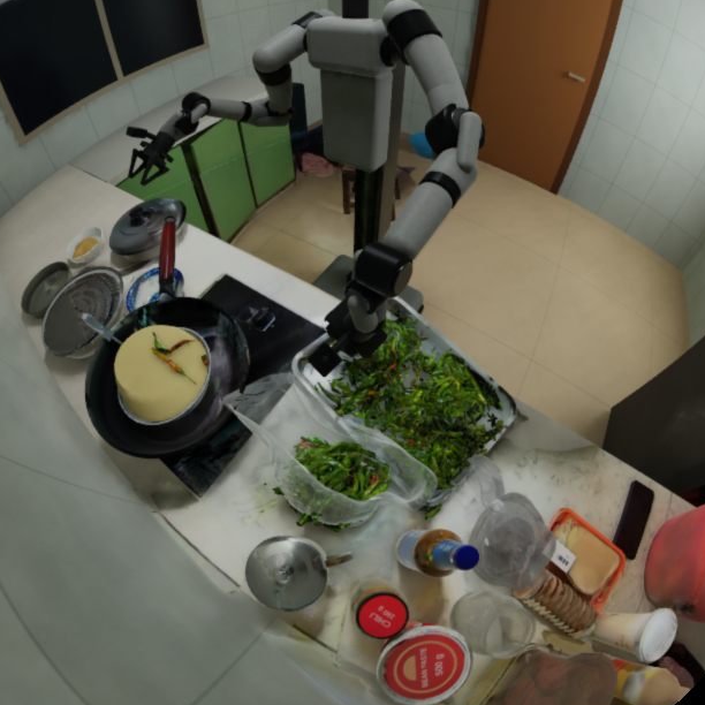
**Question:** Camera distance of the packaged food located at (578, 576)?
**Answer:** 442 mm.

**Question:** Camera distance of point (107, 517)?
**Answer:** 348 mm.

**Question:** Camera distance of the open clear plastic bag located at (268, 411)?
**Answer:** 598 mm.

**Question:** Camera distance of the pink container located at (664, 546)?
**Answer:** 440 mm.

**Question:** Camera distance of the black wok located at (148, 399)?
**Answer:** 499 mm.

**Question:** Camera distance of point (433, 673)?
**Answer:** 327 mm.

